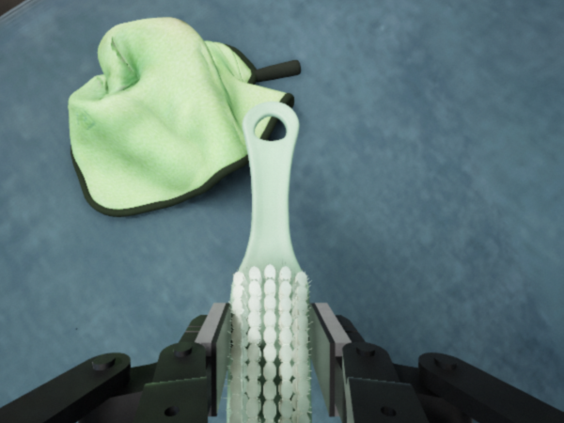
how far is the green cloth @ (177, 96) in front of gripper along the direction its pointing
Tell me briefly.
The green cloth @ (177, 96): 12.1 cm.

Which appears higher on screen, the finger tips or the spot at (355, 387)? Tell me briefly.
In the frame, the finger tips appear higher than the spot at (355, 387).

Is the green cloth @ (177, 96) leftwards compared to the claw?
Yes

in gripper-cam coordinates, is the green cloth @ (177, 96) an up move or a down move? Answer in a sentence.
Move the hand up.

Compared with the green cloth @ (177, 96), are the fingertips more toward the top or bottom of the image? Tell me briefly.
The fingertips are closer to the bottom edge than the green cloth @ (177, 96).

